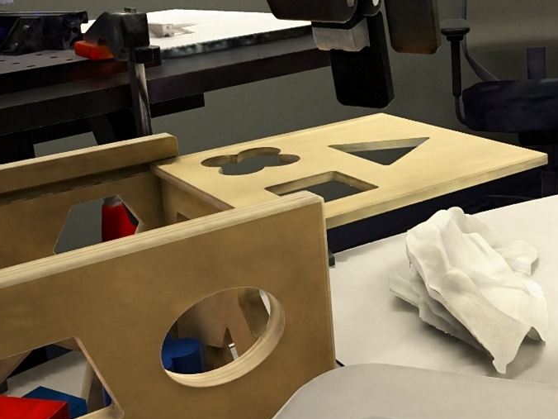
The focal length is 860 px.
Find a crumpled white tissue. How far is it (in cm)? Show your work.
Position in the image: (466, 259)
Opposite edges: (406, 233), (548, 330)
Apparent span = √((548 - 406)² + (330 - 233)²) = 172 px
Physical span ≈ 9.9 cm
Depth = focal length · physical span / apparent span = 860 · 9.9 / 172 = 49.5 cm
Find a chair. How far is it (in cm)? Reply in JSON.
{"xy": [506, 106], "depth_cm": 224.7}
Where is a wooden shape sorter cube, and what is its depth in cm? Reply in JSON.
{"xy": [210, 221], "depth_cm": 27.7}
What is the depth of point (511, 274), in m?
0.534
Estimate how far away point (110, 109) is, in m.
0.525
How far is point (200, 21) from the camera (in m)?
0.796
